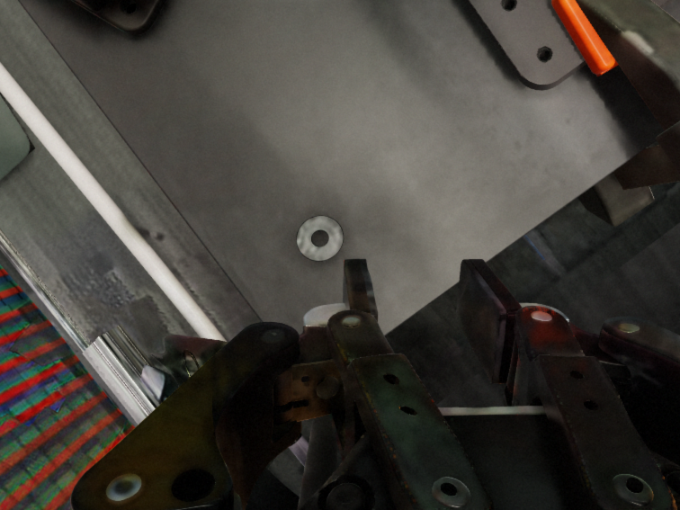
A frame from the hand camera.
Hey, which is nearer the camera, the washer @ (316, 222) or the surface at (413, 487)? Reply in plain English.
The surface at (413, 487) is closer to the camera.
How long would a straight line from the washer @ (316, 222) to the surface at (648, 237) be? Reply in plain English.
Estimated: 1056 millimetres.
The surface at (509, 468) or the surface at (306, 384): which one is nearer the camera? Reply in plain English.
It looks like the surface at (509, 468) is nearer.
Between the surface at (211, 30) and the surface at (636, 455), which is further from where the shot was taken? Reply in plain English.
The surface at (211, 30) is the more distant one.
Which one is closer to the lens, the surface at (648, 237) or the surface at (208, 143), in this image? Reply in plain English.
The surface at (208, 143), it seems.
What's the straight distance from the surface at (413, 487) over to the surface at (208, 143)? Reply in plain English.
Roughly 190 millimetres in a straight line.
